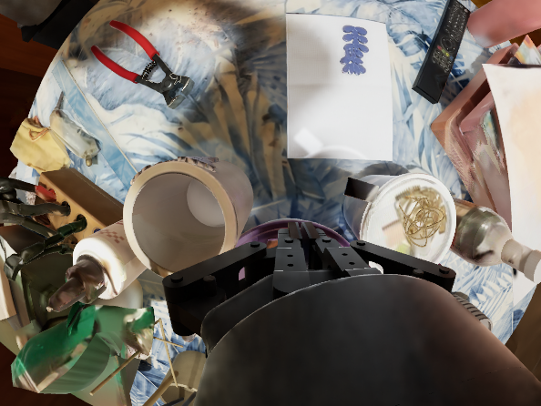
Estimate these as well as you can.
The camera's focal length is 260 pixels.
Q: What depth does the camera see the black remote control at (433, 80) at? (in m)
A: ~0.288 m.
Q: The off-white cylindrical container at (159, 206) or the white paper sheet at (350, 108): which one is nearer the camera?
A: The off-white cylindrical container.
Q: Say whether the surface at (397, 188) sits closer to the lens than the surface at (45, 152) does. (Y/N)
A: Y.
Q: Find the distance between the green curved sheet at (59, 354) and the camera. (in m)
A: ~0.157 m.
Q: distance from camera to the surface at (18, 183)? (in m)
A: ~0.226 m.
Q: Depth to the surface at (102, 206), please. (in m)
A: ~0.303 m.
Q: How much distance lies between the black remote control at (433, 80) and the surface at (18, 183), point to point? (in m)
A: ~0.591 m.
